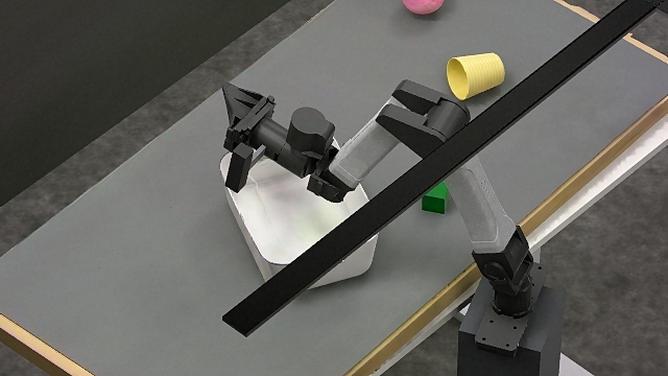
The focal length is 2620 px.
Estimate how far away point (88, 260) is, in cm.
439.8
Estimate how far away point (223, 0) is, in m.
5.807
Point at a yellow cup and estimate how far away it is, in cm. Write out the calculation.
Pixel: (460, 72)
Edges: (447, 80), (505, 72)
Apparent span = √((505 - 447)² + (80 - 72)²) = 59 px
Physical span ≈ 10.5 cm
Distance from the camera = focal length · physical span / apparent span = 2620 · 10.5 / 59 = 466.3 cm
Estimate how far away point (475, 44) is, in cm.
476.3
